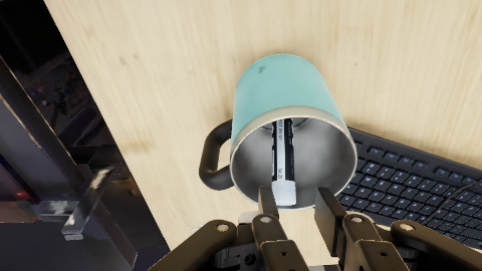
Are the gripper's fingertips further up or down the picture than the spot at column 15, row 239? up
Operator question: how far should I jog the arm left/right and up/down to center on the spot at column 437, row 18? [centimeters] right: 14.1cm, up: 12.0cm
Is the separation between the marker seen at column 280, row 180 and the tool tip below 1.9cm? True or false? false
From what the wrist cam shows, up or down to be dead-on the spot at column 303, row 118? up
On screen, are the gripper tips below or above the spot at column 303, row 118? below
